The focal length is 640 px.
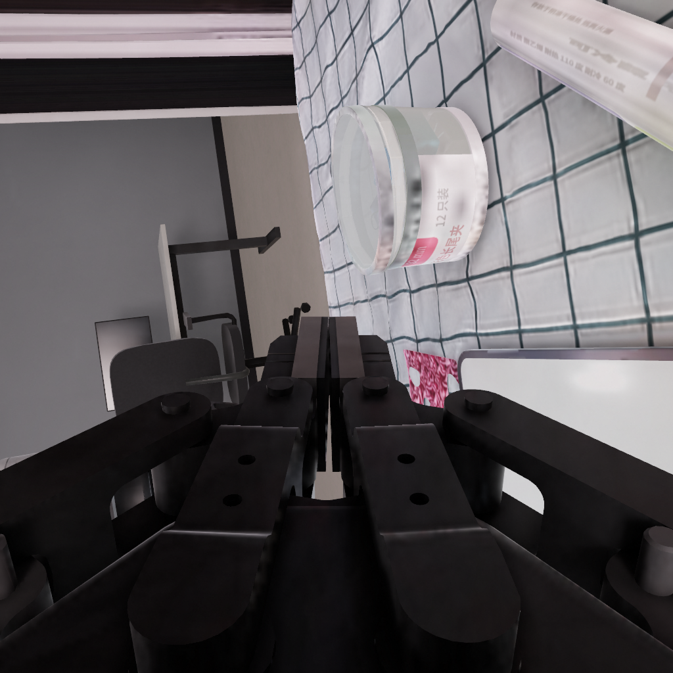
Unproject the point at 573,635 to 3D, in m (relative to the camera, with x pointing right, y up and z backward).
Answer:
(0.025, -0.032, -0.069)

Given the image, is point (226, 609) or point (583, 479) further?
point (583, 479)

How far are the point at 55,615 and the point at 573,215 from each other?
28.5 centimetres

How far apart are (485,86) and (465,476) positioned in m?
0.30

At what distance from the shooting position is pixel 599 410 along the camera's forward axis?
0.29 m

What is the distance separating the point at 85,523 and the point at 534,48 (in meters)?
0.25

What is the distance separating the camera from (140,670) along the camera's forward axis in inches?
2.42

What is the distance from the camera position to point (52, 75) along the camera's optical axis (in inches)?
40.13

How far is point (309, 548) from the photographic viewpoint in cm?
8.1

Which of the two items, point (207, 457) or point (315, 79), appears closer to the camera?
point (207, 457)

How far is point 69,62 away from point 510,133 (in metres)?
0.82

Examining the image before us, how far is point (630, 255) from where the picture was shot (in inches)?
10.64

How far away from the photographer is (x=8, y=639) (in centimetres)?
6.9

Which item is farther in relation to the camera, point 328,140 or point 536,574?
point 328,140

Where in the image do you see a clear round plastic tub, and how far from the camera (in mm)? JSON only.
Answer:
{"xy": [448, 221], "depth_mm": 366}

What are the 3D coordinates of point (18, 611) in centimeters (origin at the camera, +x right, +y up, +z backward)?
(-4.0, -3.5, -8.0)

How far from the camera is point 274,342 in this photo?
152 mm

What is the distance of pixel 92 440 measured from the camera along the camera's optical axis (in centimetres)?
10.3
